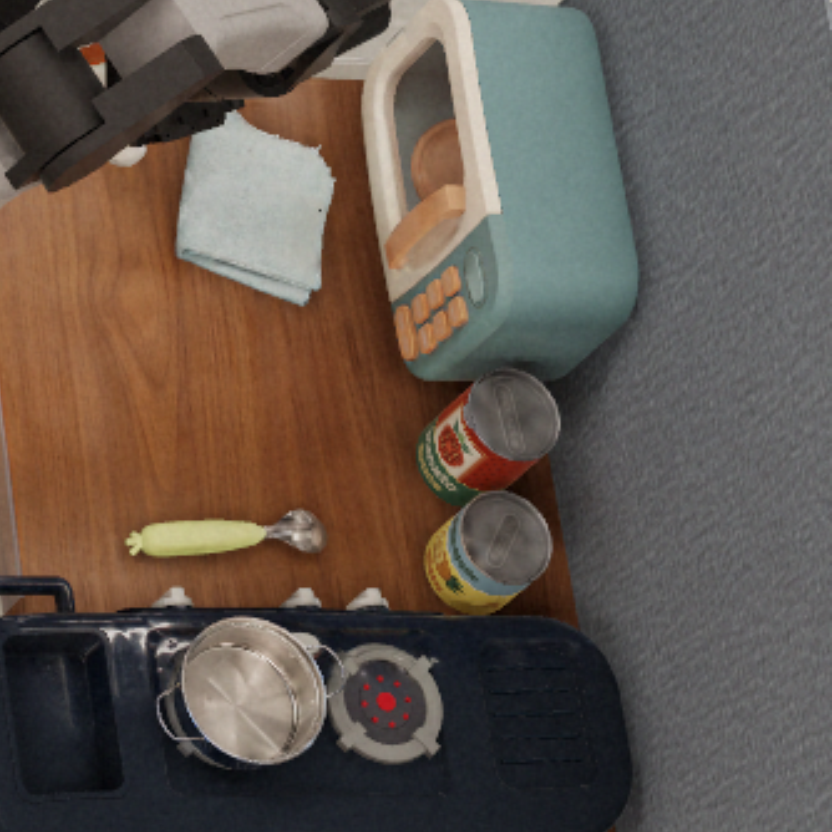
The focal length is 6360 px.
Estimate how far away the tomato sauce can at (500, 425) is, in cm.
425.4
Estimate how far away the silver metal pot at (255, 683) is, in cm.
402.1
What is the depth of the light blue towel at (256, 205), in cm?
443.0
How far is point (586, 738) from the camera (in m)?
4.12
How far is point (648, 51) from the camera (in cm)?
414.2
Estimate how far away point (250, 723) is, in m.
4.02
